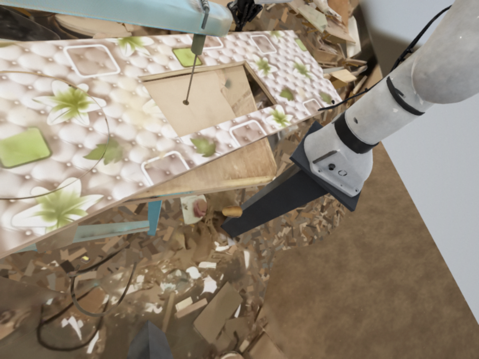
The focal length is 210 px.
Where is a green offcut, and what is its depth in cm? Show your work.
Pixel: (316, 22)
Opposite edges: (303, 5), (326, 26)
Span in pixels = sqrt((326 - 303)**2 + (26 - 5)**2) = 31 px
Real span ~ 20.0 cm
Distance = focal length * real span / span in pixels = 210 * 20.0 / 31 = 135.5 cm
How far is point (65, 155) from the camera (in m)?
0.373
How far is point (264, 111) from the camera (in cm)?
60.6
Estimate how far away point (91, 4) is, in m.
0.282
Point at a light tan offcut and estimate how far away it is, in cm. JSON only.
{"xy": [346, 75], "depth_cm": 131.4}
